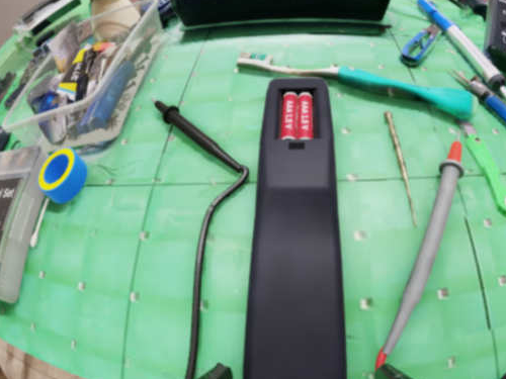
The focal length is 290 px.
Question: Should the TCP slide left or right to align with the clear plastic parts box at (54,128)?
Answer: Looks like left.

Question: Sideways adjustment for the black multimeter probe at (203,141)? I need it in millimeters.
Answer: About 63 mm to the left.

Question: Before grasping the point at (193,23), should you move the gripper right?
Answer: No.

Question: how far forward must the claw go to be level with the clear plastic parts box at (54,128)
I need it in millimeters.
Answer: Looks like 109 mm.

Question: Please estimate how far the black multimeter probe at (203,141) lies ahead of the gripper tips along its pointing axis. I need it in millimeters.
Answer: Close to 115 mm.

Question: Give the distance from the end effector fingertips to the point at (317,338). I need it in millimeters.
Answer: 17 mm away.

